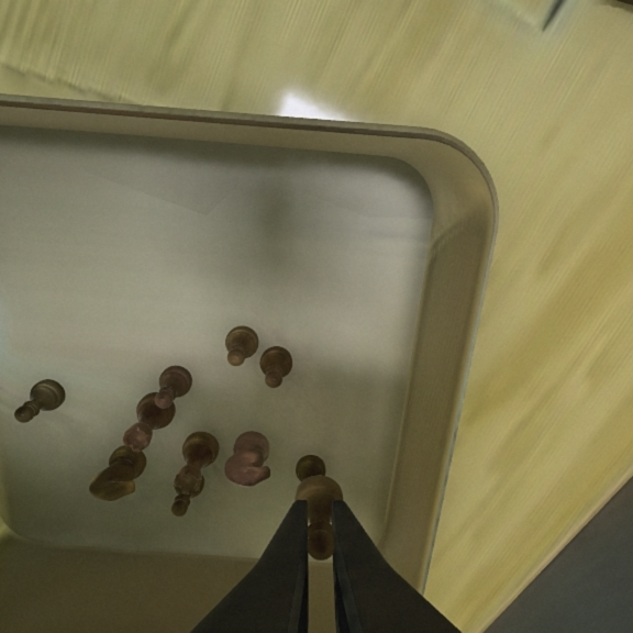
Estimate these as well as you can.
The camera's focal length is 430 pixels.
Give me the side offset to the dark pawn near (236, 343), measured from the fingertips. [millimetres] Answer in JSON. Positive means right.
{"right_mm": -31}
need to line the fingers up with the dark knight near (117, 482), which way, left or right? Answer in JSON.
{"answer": "left"}
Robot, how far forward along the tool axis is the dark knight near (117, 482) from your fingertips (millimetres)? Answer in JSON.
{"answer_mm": 52}
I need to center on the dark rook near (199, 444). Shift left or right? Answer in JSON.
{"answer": "left"}
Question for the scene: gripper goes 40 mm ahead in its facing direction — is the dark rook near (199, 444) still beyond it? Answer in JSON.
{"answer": true}
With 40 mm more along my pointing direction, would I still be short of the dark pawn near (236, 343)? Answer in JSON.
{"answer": true}
